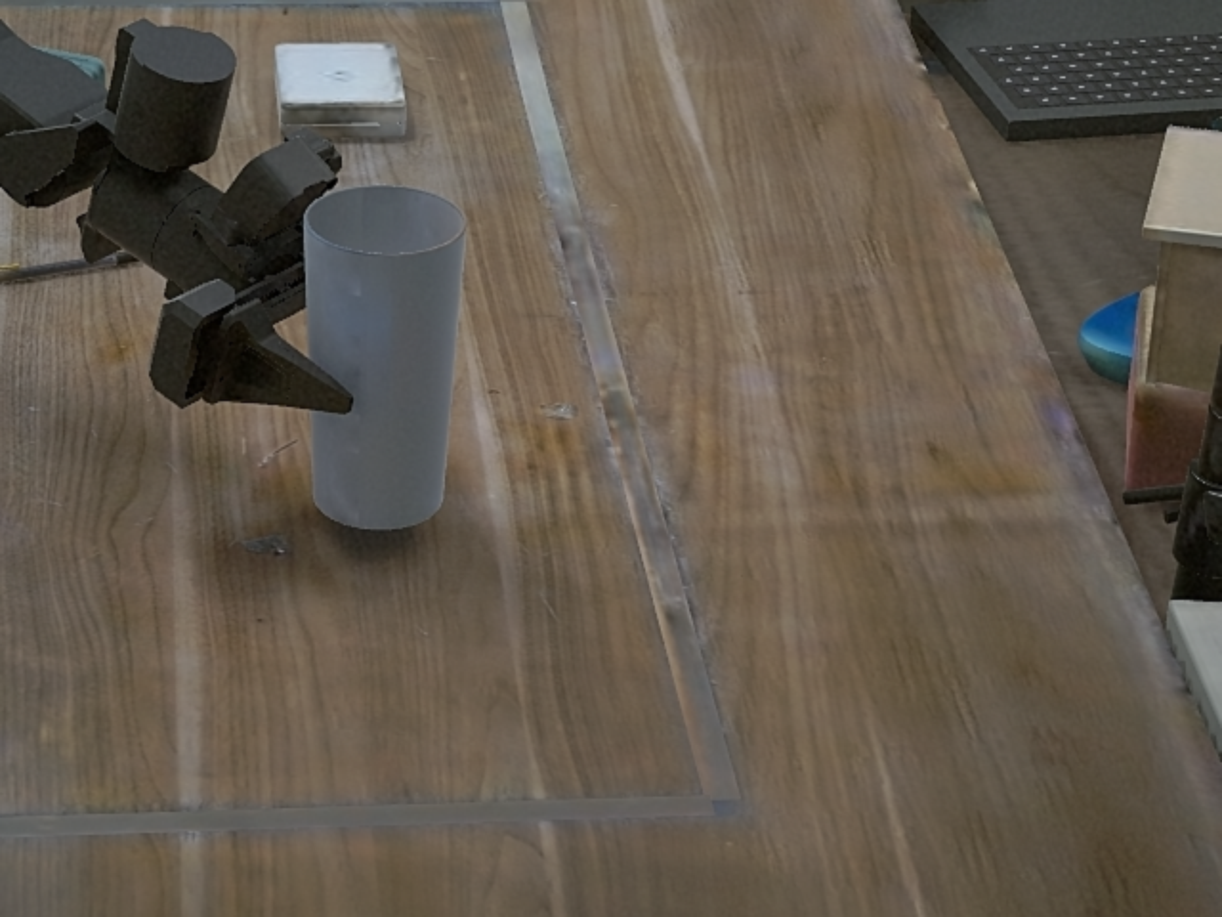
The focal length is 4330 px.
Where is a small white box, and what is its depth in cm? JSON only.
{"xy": [348, 77], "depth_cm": 284.8}
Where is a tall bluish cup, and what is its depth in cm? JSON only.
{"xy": [371, 453], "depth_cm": 230.6}
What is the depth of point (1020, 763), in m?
2.182
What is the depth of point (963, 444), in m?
2.483
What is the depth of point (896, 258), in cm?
269.7
